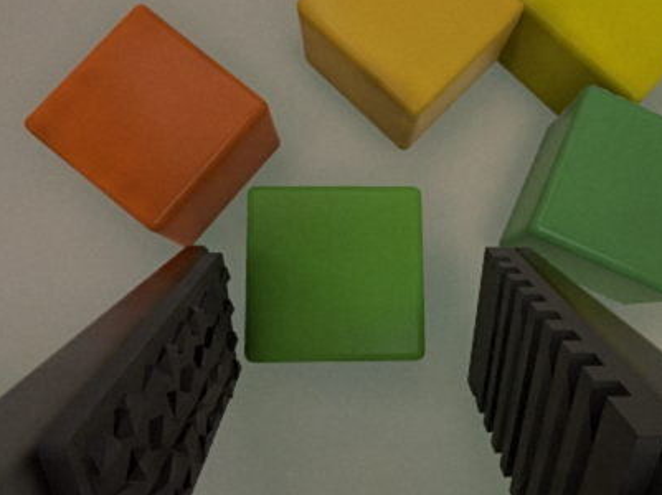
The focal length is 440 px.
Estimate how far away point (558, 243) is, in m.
0.072
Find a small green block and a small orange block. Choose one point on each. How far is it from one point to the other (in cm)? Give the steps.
Small green block: at (368, 268), depth ≈ 7.0 cm
Small orange block: at (108, 119), depth ≈ 7.1 cm
Gap in the image plane ≈ 4.9 cm
Depth gap = 7.1 − 7.0 = 0.1 cm
Total distance = √(gap in the image plane² + depth gap²) = √(4.9² + 0.1²) = 4.9 cm
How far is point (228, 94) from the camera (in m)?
0.072
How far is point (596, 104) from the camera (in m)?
0.074
